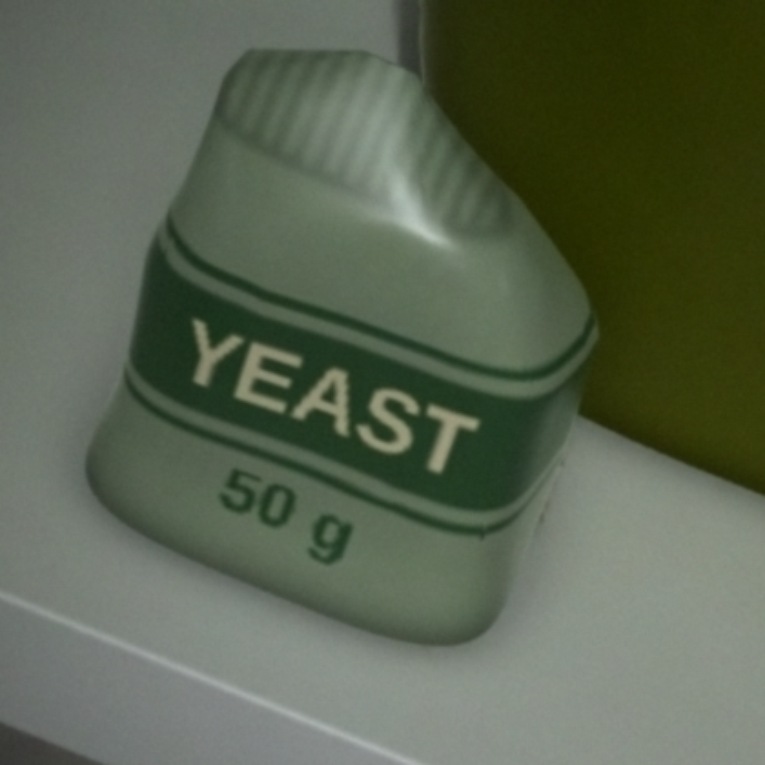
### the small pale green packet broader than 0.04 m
Yes

